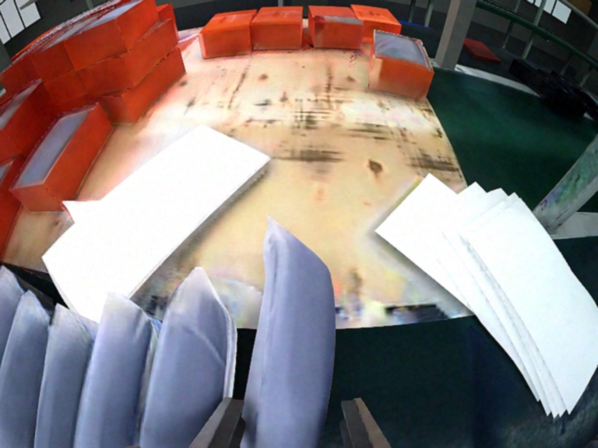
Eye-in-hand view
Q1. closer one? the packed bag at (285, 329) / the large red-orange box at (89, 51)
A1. The packed bag is in front.

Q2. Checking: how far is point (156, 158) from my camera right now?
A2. Point (156, 158) sits about 31.6 centimeters away.

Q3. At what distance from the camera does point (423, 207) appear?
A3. Around 28.1 centimeters.

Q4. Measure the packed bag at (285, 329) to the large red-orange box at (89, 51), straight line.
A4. Best guess: 48.3 centimeters.

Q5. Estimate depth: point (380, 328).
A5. The camera is 21.9 centimeters from point (380, 328).

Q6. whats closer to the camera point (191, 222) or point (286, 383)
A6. Point (286, 383) is the nearer one.

